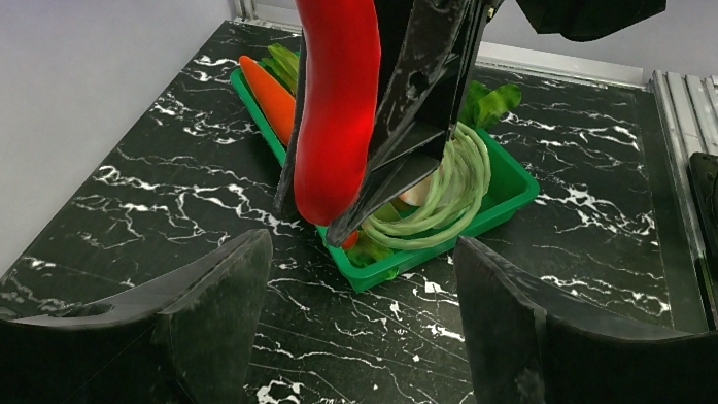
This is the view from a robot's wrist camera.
The actual distance between the green leafy vegetable at column 285, row 59 and the orange carrot at column 279, row 113 is close to 11.9 cm.
The scene depth at the orange carrot at column 279, row 113 is 53.7 cm.
From where the picture was taken, the red chili pepper at column 337, row 78 is about 14.7 cm away.
A straight line from the red chili pepper at column 337, row 78 to the spot at column 535, row 331 would be 9.9 cm long.
For the spot at column 191, row 49 versus the green leafy vegetable at column 285, row 59, the deeper object is the spot at column 191, row 49.
Between the spot at column 23, row 301 and the spot at column 68, row 193, the greater distance from the camera belongs to the spot at column 68, row 193.
The spot at column 559, row 375 lies at roughly 7.7 cm from the camera.
By my estimate, the spot at column 436, row 257 is 51.6 cm from the camera.
